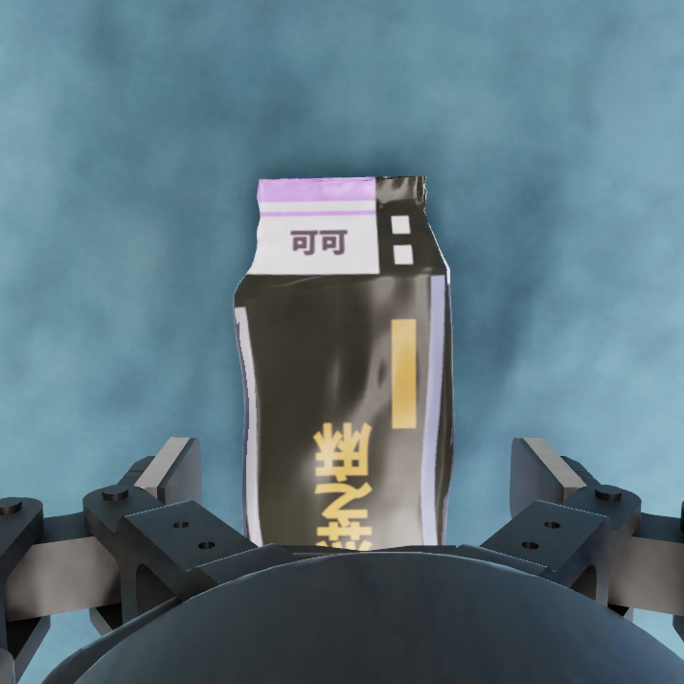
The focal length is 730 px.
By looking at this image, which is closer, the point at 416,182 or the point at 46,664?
the point at 416,182

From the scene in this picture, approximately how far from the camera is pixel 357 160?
0.20m

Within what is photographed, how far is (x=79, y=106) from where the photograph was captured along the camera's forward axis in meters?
0.20

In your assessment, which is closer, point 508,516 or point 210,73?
point 210,73

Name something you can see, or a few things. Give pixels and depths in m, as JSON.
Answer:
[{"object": "black wrapped snack", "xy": [331, 266], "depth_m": 0.170}]

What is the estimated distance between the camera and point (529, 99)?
199 millimetres

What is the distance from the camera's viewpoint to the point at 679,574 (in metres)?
0.13

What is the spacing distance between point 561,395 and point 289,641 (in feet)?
0.58

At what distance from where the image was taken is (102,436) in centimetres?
21.4

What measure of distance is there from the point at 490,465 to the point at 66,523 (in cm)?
12.3

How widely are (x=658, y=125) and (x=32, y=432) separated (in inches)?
7.83

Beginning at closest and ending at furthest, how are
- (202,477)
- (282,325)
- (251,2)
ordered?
(282,325), (251,2), (202,477)

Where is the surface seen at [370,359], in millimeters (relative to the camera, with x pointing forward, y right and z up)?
(171, 7, -4)

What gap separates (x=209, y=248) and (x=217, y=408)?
0.153ft

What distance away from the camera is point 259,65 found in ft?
0.65

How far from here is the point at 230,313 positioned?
20.8 centimetres

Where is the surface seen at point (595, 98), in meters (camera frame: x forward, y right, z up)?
(0.199, 0.070, 0.067)

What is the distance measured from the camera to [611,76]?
19.8cm
